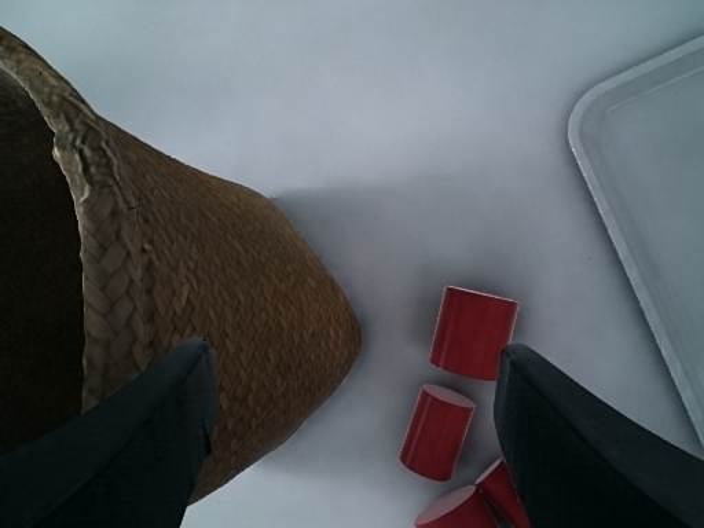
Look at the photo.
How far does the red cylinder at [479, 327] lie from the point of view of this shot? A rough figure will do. Its depth is about 12 inches.
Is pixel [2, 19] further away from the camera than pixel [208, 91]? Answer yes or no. yes
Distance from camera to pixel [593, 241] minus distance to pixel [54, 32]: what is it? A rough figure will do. About -8 inches.
